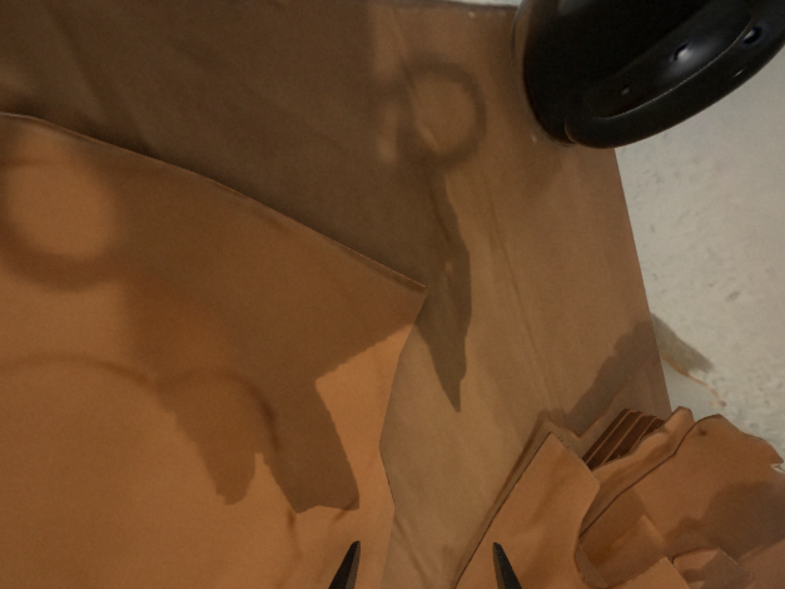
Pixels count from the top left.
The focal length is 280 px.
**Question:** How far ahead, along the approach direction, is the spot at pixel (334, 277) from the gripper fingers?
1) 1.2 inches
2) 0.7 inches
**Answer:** 1

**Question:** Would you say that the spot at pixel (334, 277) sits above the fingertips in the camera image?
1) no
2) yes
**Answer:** 2

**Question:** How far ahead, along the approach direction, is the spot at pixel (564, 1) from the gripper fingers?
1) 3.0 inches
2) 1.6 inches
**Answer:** 1

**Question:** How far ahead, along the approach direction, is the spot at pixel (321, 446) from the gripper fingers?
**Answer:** 0.5 inches

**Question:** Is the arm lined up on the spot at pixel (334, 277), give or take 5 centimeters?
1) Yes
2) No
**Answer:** 2

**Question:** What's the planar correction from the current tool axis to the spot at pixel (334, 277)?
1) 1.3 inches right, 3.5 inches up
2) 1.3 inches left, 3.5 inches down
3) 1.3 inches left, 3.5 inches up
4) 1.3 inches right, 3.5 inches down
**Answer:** 3

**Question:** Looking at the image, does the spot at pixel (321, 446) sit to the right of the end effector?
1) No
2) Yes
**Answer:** 1

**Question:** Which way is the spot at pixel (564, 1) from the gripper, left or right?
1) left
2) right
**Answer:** 2

